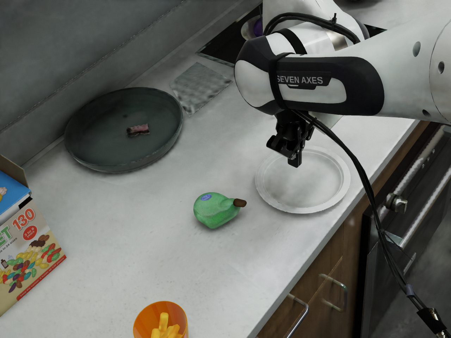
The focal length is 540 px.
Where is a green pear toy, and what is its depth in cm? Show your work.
Location: (213, 215)
Edges: (193, 205), (234, 216)
Apparent size = √((234 − 193)² + (216 − 205)²) = 42 px
Physical size ≈ 7.5 cm
Depth = focal length × physical size / apparent size = 540 × 7.5 / 42 = 96.4 cm
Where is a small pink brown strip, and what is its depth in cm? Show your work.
Location: (136, 131)
Edges: (126, 132), (149, 128)
Apparent size = √((149 − 126)² + (132 − 128)²) = 23 px
Physical size ≈ 4.9 cm
Depth = focal length × physical size / apparent size = 540 × 4.9 / 23 = 115.0 cm
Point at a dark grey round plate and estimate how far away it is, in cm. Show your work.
Location: (109, 116)
Edges: (66, 149), (182, 110)
Apparent size = √((182 − 66)² + (149 − 110)²) = 122 px
Physical size ≈ 26.0 cm
Depth = focal length × physical size / apparent size = 540 × 26.0 / 122 = 115.1 cm
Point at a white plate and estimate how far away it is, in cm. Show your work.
Location: (313, 192)
Edges: (257, 190), (349, 170)
Apparent size = √((349 − 257)² + (190 − 170)²) = 94 px
Physical size ≈ 17.5 cm
Depth = focal length × physical size / apparent size = 540 × 17.5 / 94 = 100.5 cm
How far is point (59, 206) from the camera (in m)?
1.07
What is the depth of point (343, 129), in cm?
111.6
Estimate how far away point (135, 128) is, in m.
1.18
